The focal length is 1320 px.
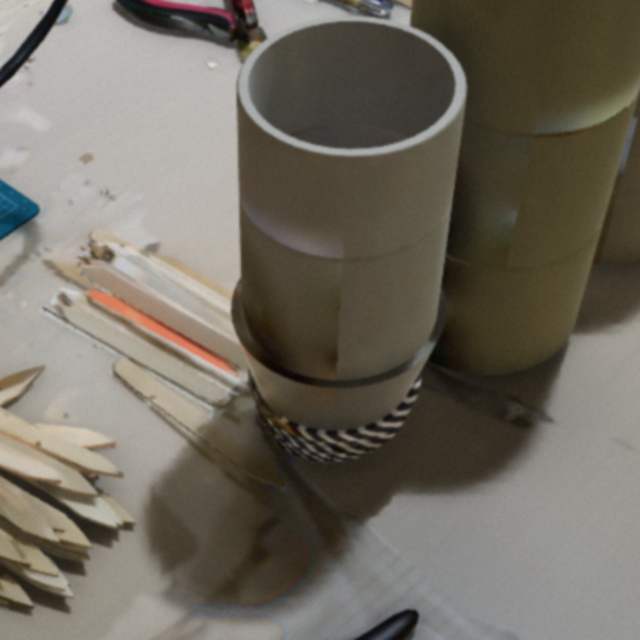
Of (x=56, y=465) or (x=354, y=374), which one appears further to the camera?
(x=56, y=465)

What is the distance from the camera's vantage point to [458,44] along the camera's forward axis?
486mm

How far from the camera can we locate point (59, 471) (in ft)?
1.814

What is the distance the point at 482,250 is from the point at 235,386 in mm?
132

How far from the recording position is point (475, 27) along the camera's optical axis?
0.475 m

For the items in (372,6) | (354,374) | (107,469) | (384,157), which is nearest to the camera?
(384,157)

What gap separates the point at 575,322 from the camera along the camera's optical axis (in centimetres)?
63.2

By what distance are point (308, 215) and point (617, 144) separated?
0.148 metres

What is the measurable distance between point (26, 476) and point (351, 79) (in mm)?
211

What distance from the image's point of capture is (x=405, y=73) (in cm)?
49.2

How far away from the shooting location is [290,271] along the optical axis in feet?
1.569

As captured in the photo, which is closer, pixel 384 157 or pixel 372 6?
pixel 384 157

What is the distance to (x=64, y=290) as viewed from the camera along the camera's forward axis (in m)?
0.640

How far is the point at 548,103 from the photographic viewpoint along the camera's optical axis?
1.606 feet

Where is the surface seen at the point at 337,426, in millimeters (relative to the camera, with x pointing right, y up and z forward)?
(7, -44, 547)

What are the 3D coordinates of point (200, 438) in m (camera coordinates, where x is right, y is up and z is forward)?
(-0.053, -0.052, 0.585)

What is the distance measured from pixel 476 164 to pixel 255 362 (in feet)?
0.384

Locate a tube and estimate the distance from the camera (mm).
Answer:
(307, 167), 438 mm
